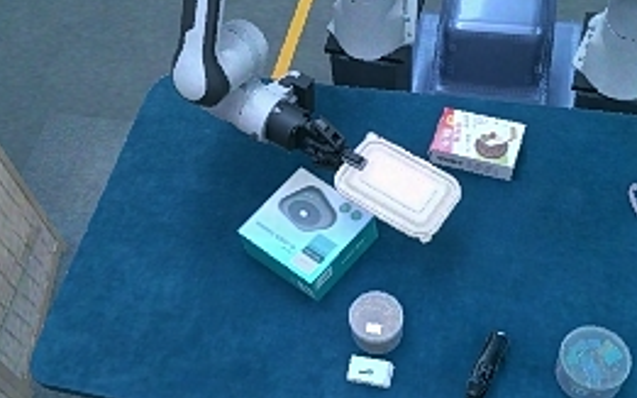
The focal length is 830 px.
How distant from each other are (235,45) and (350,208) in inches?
13.24

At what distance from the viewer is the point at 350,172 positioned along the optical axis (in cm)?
135.3

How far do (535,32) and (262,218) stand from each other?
0.70 meters

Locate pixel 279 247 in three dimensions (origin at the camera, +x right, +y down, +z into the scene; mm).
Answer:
(-66, 81, 1389)

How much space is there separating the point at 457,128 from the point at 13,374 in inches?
49.62

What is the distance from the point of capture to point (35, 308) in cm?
219.4

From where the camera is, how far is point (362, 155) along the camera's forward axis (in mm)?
1369

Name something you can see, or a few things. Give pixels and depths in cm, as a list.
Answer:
- small white box (364, 374): 132.2 cm
- snack box (501, 150): 150.4 cm
- black stapler (494, 357): 128.0 cm

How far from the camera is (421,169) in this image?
1352 millimetres

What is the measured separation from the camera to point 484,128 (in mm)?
1535

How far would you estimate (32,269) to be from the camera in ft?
7.17

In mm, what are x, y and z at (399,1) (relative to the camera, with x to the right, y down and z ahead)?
(160, -394, 1662)

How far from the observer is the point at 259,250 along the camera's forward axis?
1.41 metres

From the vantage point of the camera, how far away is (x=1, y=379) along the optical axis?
6.477 ft
